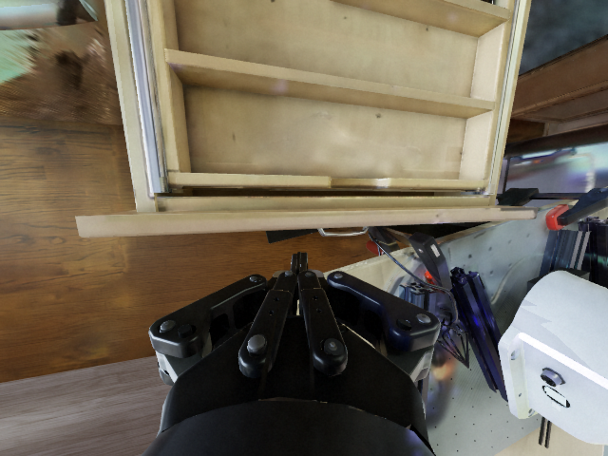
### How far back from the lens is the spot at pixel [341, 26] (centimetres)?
21.6 centimetres.

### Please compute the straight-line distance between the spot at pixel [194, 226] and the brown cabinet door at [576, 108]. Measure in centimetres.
189.8 centimetres.

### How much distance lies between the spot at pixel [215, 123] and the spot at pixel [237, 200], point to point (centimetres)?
8.8 centimetres.

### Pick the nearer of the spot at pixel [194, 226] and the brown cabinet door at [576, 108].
The spot at pixel [194, 226].

